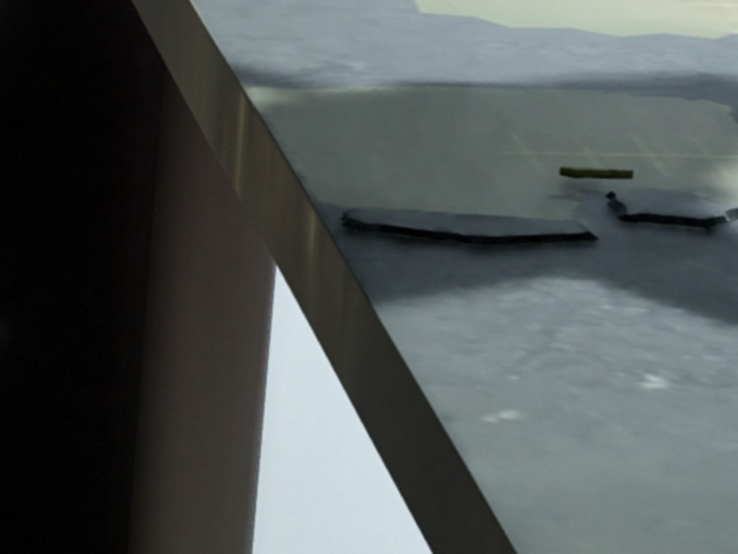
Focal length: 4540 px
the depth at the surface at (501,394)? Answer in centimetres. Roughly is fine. Roughly 61 cm.
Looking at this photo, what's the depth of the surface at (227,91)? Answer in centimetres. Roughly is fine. Roughly 77 cm.
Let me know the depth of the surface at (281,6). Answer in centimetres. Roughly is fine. Roughly 81 cm.
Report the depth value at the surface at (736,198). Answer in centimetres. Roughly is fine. Roughly 71 cm.
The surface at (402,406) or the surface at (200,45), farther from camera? The surface at (200,45).
